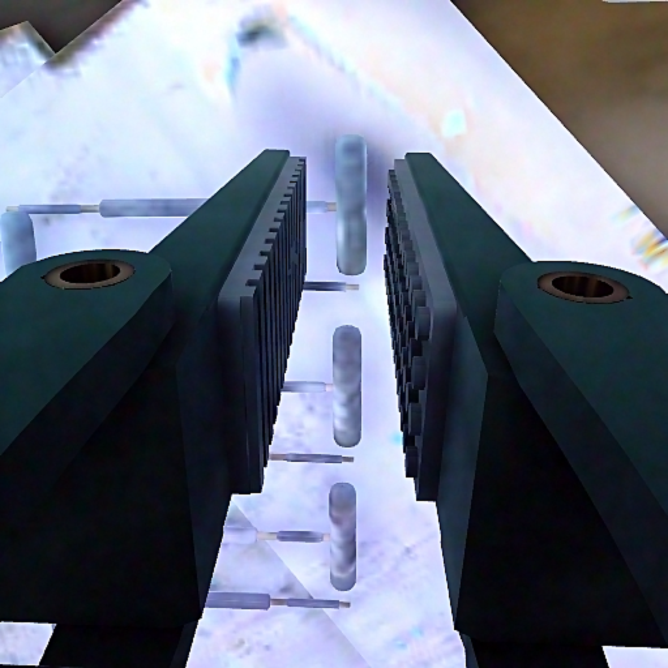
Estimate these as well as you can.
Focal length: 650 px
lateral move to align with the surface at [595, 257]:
Right by 6cm
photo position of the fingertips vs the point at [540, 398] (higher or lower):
Higher
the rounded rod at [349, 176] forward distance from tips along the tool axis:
2cm
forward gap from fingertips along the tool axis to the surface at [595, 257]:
3cm
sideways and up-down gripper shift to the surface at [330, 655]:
Left by 0cm, down by 13cm
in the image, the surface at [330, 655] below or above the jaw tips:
Below
